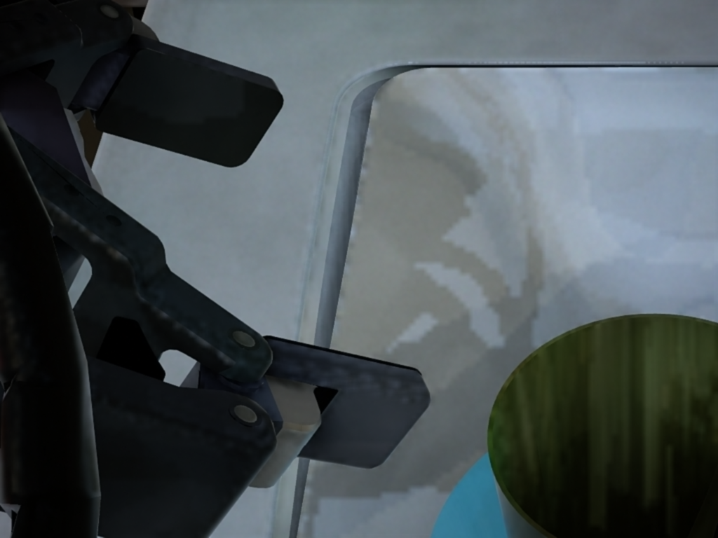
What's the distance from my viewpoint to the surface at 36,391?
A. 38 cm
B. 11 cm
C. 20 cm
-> C
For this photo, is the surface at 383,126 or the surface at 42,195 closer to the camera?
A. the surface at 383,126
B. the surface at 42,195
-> B
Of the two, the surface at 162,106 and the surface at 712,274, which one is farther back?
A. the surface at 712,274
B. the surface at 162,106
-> A
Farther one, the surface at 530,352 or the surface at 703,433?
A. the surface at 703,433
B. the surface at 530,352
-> B
